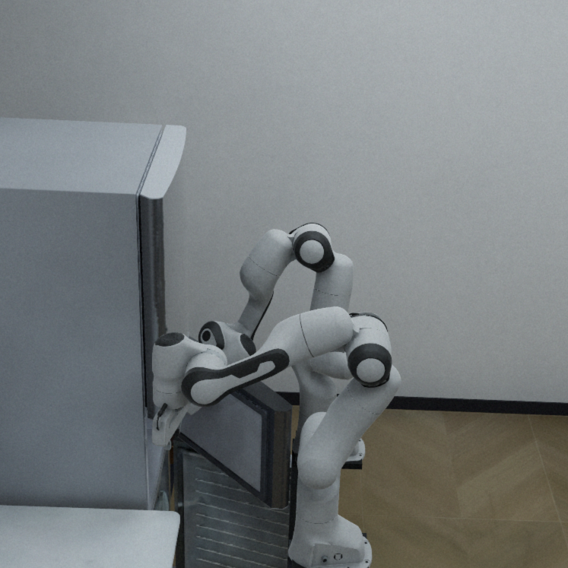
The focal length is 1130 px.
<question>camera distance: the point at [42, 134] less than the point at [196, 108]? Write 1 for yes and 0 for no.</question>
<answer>1</answer>
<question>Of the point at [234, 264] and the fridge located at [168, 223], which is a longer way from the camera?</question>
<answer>the point at [234, 264]</answer>
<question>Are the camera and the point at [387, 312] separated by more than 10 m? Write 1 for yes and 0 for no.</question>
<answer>0</answer>
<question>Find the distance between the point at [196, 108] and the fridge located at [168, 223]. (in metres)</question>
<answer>1.74 m</answer>
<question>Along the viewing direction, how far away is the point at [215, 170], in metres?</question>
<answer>4.76 m</answer>
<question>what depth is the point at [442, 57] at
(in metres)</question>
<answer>4.52 m</answer>
